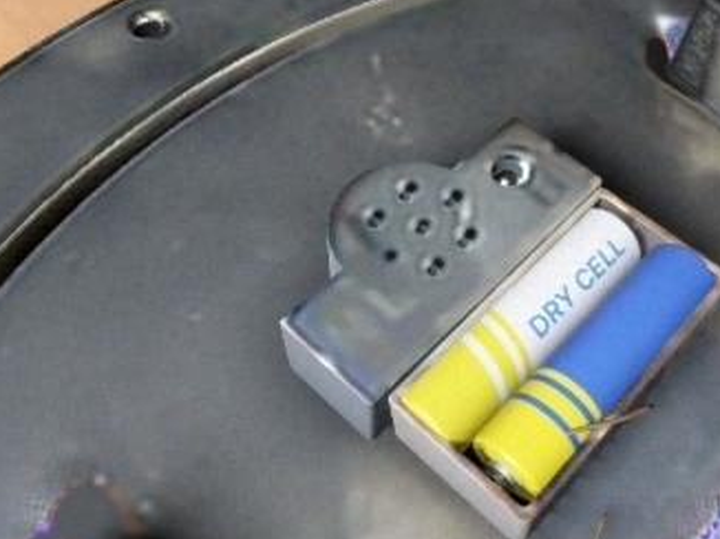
Work out how far the grey perforated block seen at column 407, row 288 is from the camera's viewpoint.
A: 12.2 cm
B: 6.2 cm
-> A
Tell me which of pixel column 345, row 436 and pixel column 111, row 213 is more distant from the lens.
A: pixel column 345, row 436
B: pixel column 111, row 213
-> B
Pixel column 210, row 429 and the grey perforated block seen at column 407, row 288: distance?
A: 7.0 cm
B: 12.3 cm
C: 4.0 cm
-> C
